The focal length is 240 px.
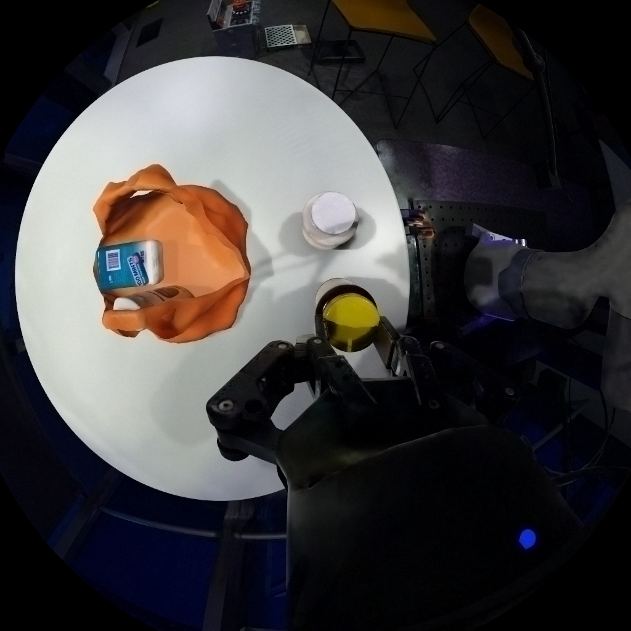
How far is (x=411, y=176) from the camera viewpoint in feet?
1.296

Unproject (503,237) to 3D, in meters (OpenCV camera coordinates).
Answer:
(0.391, -0.162, 0.382)

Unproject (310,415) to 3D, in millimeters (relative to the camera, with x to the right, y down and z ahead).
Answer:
(-2, 35, 79)

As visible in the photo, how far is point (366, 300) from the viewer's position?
158 millimetres

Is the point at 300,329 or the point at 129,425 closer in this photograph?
the point at 300,329

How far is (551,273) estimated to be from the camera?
212mm

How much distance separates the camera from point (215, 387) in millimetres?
332

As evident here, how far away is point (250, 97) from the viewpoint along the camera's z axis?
24.3cm

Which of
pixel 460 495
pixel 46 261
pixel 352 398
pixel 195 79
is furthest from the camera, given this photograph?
pixel 46 261

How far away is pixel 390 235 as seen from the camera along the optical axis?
11.73 inches

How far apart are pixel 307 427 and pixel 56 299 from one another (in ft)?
1.842

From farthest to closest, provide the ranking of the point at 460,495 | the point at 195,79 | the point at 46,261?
the point at 46,261 → the point at 195,79 → the point at 460,495

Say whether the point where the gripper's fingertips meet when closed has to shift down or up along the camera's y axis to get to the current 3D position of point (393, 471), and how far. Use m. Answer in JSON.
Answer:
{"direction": "down", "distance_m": 0.020}

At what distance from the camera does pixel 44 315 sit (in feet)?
0.947

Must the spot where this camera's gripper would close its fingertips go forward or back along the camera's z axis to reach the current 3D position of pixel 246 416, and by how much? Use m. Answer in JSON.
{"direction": "back", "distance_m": 0.096}

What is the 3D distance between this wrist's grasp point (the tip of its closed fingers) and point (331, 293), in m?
0.030

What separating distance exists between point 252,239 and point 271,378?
0.234 meters

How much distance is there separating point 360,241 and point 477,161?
41.4 centimetres

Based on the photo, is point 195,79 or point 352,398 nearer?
point 352,398

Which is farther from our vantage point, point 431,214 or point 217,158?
point 431,214

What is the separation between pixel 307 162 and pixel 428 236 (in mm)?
262

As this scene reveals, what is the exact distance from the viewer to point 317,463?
0.199 feet

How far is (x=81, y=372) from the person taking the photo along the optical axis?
1.046ft

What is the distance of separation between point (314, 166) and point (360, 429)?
30.8 centimetres

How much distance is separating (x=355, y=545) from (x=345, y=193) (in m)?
0.324

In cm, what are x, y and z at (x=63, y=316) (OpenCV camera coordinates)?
(-49.6, 0.2, 29.3)

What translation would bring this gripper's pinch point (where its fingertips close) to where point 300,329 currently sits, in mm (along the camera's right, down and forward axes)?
(-44, 9, 145)
